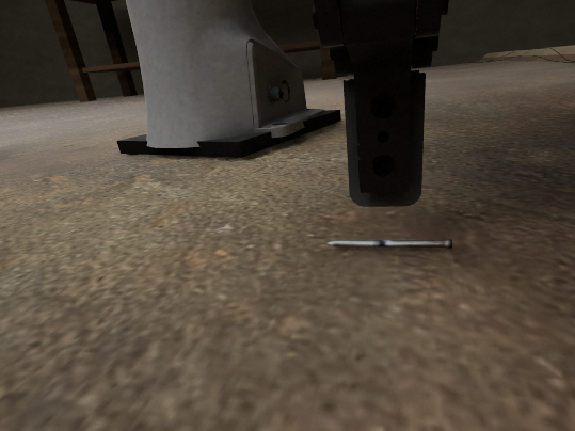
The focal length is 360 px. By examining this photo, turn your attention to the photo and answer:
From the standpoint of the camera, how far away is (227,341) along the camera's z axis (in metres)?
0.100

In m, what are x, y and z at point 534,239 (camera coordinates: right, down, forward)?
(0.097, 0.009, 0.132)

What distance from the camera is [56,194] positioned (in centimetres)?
27.5

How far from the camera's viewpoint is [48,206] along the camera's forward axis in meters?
0.248

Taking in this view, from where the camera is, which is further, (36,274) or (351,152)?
(36,274)

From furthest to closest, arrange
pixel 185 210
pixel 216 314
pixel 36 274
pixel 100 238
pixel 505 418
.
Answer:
pixel 185 210 → pixel 100 238 → pixel 36 274 → pixel 216 314 → pixel 505 418

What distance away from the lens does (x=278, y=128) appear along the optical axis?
1.166 ft

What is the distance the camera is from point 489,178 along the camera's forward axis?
8.15 inches

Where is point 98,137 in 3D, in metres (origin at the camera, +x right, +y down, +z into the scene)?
(-0.295, -0.122, 0.612)

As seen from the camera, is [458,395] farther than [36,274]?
No

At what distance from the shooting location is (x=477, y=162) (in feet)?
0.794

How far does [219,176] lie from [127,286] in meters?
0.154

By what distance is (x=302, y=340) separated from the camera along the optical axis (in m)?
0.096

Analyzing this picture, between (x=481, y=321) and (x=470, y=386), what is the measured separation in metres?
0.024

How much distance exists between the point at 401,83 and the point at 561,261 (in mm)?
85

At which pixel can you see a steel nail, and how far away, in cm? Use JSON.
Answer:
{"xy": [431, 243], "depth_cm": 13.2}

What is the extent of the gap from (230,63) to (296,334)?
0.297 metres

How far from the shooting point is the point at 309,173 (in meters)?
0.262
